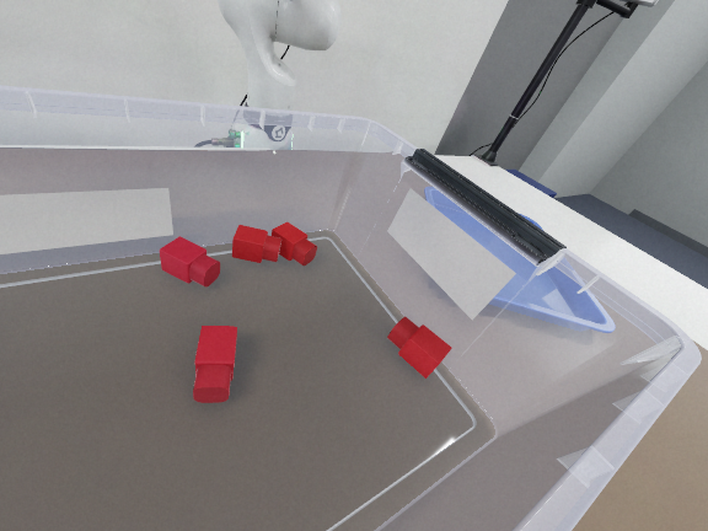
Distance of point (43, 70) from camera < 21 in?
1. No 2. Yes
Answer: 1.
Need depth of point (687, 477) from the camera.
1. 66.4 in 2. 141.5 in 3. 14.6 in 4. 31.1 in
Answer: 3.
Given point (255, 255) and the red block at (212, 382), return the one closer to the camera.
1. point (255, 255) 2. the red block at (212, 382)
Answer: 2.
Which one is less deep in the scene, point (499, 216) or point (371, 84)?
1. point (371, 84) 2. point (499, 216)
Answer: 2.
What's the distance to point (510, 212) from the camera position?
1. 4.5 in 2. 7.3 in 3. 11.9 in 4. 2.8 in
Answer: 3.
